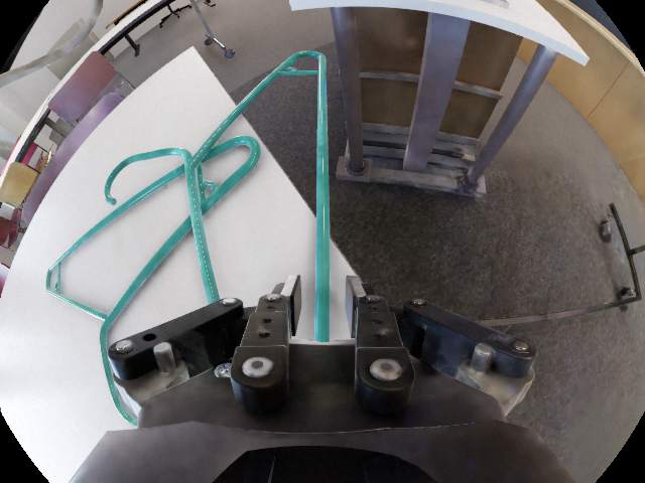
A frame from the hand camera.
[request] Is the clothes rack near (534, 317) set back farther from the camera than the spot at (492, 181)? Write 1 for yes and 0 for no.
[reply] 0
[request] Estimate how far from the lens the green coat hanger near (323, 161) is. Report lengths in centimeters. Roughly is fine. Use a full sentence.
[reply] Looking through the camera, the green coat hanger near (323, 161) is about 19 cm away.
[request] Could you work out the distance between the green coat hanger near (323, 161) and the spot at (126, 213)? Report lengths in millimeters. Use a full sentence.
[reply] From the green coat hanger near (323, 161) to the spot at (126, 213) it is 225 mm.
